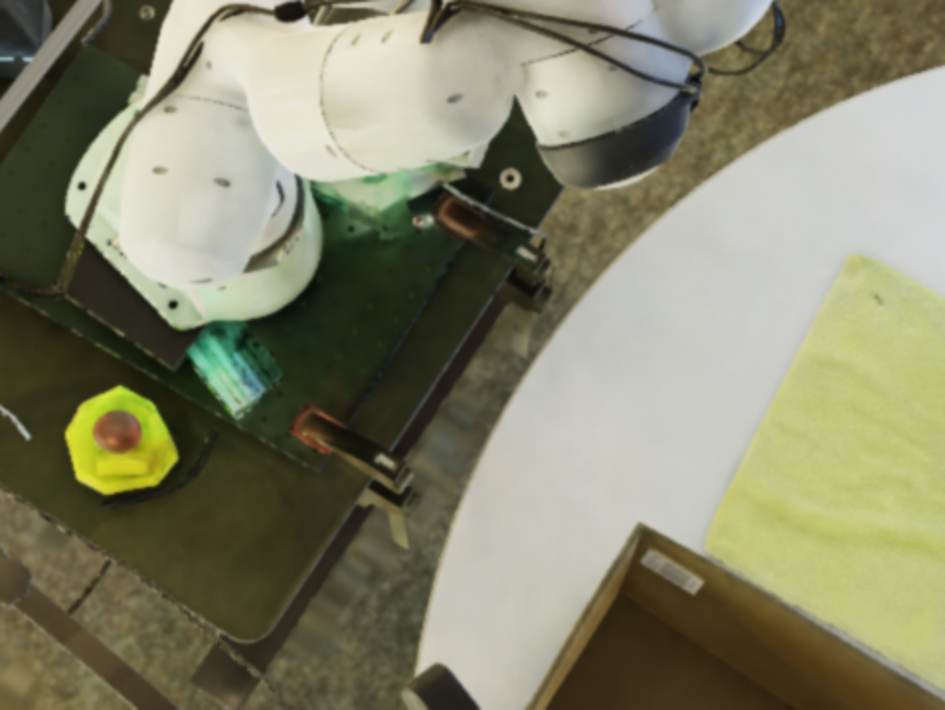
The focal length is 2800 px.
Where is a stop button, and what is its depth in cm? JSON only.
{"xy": [111, 434], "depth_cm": 232.5}
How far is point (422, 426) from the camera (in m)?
3.126
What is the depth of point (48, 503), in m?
2.397
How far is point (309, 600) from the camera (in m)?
3.058
